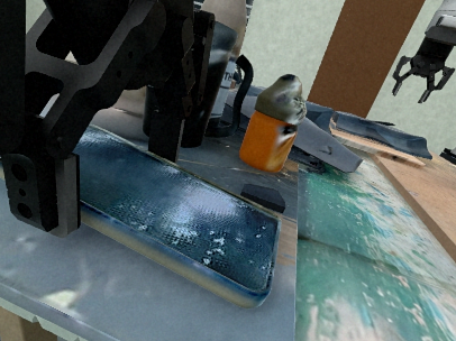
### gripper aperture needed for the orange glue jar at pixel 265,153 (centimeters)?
5.3cm

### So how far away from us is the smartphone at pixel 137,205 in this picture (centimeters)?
12.3cm

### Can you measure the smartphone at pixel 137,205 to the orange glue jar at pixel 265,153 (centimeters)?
16.7cm

